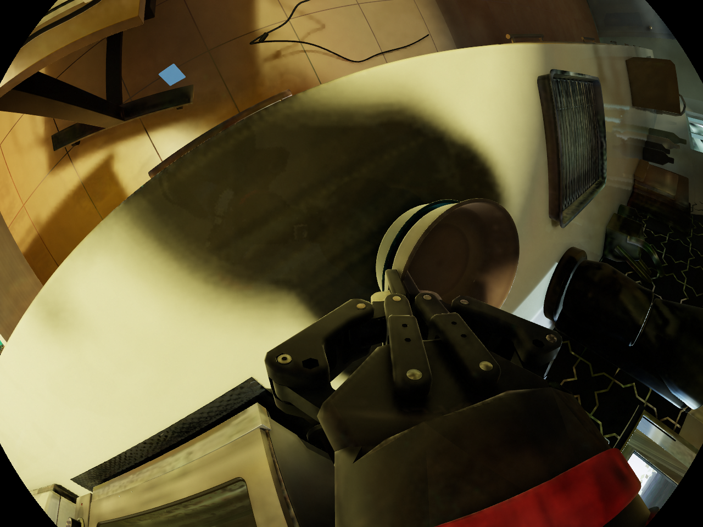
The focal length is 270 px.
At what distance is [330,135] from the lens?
0.619ft

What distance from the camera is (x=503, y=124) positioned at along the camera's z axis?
0.255 meters

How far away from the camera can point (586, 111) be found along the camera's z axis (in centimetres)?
31.9

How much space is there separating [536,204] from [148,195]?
1.492 ft

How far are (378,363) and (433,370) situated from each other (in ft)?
0.065

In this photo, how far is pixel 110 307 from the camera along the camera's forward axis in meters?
0.155

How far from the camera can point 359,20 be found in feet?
2.955

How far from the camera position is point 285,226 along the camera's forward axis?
0.200 meters

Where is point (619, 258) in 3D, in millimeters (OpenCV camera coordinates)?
(825, -16, 549)

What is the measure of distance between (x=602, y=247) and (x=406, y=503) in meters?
0.955

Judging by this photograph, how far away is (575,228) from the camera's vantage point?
432mm

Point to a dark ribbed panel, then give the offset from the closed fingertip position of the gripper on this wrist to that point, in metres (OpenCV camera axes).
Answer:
(577, 178), offset (0.380, -0.166, 0.177)

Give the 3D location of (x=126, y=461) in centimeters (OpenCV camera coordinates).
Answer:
(-28.9, 25.4, 19.5)

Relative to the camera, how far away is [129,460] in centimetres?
19.7

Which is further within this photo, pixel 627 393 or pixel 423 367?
pixel 627 393

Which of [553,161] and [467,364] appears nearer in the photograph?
[467,364]

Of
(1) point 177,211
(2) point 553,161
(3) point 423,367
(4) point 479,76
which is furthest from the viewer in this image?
(2) point 553,161

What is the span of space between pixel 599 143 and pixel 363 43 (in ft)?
3.470
